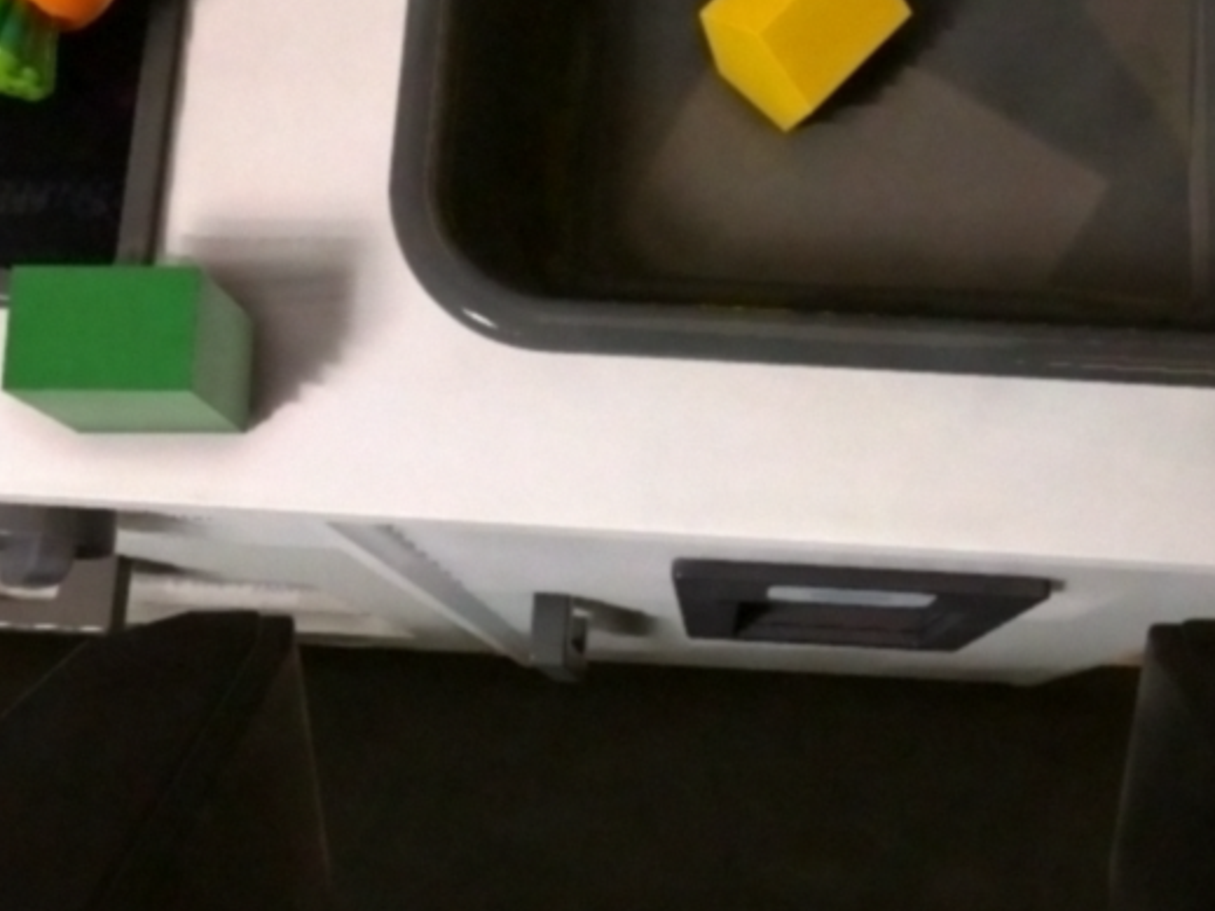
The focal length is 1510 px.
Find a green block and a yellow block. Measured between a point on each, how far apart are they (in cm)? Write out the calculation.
Green block: at (167, 324), depth ≈ 30.3 cm
Yellow block: at (769, 17), depth ≈ 38.1 cm
Difference in the image plane ≈ 15.1 cm
Depth difference = 38.1 − 30.3 = 7.8 cm
Total distance = √(difference in the image plane² + depth difference²) = √(15.1² + 7.8²) = 17.0 cm
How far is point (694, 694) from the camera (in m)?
0.88
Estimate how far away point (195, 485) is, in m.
0.34
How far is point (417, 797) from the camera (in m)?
0.87
